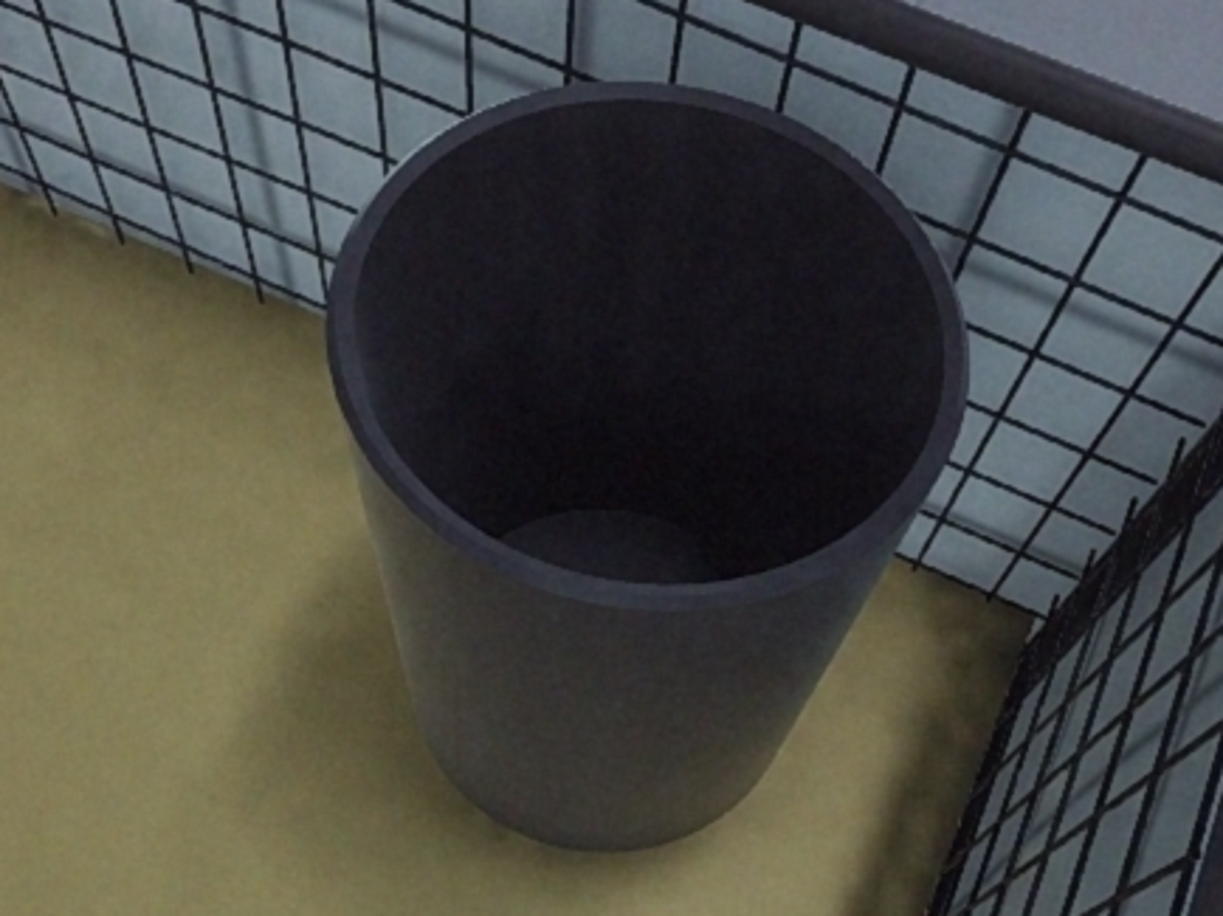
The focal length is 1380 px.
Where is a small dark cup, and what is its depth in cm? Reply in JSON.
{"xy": [556, 415], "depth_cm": 18.9}
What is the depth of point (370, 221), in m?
0.131
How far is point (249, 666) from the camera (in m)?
0.200
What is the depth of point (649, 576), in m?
0.209
